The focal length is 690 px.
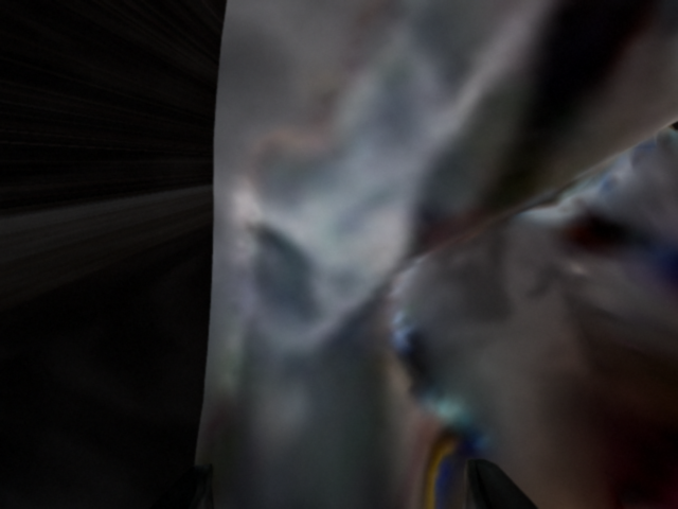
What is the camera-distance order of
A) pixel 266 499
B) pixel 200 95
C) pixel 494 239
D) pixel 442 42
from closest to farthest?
1. pixel 442 42
2. pixel 266 499
3. pixel 494 239
4. pixel 200 95

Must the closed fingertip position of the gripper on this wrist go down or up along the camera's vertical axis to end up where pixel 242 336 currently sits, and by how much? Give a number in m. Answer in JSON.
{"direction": "up", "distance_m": 0.022}

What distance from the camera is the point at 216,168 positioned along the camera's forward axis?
0.11 meters

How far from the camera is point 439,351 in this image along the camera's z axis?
0.392 ft

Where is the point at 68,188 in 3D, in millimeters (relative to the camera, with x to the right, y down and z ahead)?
(-72, -18, 182)

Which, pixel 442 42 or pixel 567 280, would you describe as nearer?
pixel 442 42

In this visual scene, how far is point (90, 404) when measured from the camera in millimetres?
202

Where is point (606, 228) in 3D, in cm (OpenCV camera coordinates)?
(3.8, -0.4, 9.7)

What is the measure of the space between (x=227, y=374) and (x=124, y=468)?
119 mm

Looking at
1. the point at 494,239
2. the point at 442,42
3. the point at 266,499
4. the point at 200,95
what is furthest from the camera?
the point at 200,95

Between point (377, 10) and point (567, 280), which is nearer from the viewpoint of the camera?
point (377, 10)

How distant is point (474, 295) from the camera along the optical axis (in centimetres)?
12.0

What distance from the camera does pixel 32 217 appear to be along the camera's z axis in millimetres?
187

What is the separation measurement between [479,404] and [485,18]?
0.08 metres

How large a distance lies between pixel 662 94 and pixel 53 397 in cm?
18.9

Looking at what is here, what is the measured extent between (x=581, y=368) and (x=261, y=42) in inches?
3.25

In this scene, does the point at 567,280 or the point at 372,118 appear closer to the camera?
the point at 372,118

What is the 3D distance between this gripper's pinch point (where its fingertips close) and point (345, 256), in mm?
35

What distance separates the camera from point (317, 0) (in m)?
0.08

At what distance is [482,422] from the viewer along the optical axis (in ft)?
0.41

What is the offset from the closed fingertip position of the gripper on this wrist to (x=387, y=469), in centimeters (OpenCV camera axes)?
(0.8, -0.3, 0.5)

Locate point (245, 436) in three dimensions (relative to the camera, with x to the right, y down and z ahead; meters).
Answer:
(-0.014, 0.026, 0.099)

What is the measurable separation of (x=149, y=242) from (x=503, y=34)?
135 mm

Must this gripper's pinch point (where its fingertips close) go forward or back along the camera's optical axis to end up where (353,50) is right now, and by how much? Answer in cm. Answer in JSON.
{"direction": "back", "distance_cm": 1.8}

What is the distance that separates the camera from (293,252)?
10.5 centimetres

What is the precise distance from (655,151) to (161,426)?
0.502 ft

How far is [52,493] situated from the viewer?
214mm
